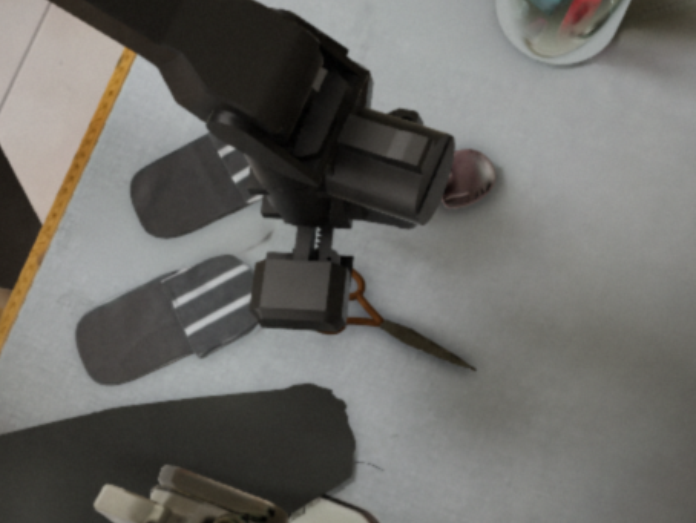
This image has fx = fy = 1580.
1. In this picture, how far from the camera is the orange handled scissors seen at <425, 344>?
around 115.9 centimeters
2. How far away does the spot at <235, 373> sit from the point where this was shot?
around 115.6 centimeters
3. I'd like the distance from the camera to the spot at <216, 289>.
around 116.7 centimeters
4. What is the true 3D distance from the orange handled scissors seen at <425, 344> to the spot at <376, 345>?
around 3.6 centimeters
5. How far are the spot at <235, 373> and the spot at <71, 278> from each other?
around 14.1 centimeters
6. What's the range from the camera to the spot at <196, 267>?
around 117.2 centimeters
